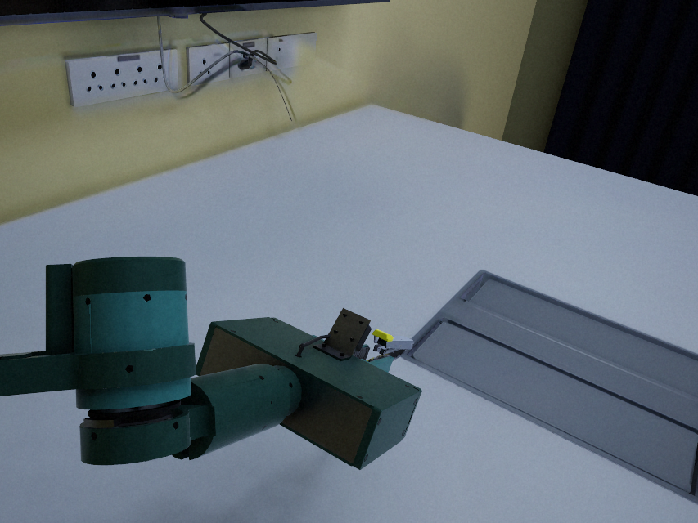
(1) What is the distance between the camera and the grey cable tray cover at (477, 355) (centimeters)? Digits only.
Solution: 80.6
(2) Given pixel (260, 424) and pixel (400, 145), return the one closer to the camera.
Solution: pixel (260, 424)
(3) Tell me how far it is between pixel (260, 424) and the grey cable tray cover at (477, 355). Give it in centimeters. Digits only.
Solution: 51.7
(4) Between pixel (400, 145) and pixel (583, 243), what's the distance (centimeters)? Digits only.
Solution: 59.7
